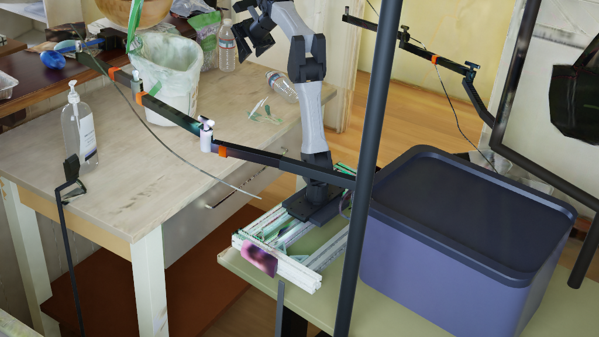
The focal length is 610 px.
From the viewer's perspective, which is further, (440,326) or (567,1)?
(567,1)

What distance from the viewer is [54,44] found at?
2017mm

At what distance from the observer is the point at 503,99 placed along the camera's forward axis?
163.3cm

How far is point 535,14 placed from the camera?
150.2 cm

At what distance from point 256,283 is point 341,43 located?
2211 mm

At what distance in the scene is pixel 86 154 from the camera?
5.448 feet

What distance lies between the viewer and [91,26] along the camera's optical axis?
2.167 metres

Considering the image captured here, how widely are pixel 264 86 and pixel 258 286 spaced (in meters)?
0.893

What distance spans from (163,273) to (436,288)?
75.7 centimetres

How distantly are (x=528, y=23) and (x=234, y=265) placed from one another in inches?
37.88

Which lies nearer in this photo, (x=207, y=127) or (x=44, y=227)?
(x=207, y=127)

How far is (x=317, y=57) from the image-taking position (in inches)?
64.73

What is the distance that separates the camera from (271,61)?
12.554ft

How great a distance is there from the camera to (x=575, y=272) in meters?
1.594

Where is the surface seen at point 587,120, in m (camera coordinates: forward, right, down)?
(2.853, 1.341, -0.222)

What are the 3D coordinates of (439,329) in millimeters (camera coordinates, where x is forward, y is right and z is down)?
(1471, 336, 385)

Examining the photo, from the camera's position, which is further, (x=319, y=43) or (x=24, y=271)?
(x=24, y=271)
